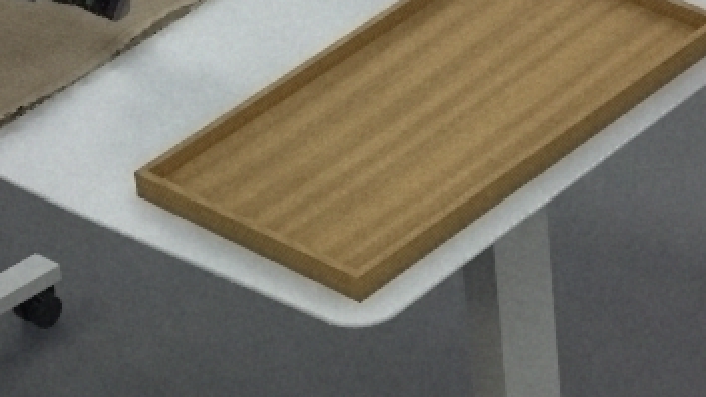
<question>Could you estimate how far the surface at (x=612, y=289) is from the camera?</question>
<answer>Roughly 4.25 metres.</answer>
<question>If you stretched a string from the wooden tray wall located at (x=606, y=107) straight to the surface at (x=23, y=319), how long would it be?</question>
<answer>Roughly 1.38 metres.</answer>
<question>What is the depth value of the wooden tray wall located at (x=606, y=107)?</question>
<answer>Roughly 3.08 metres.</answer>
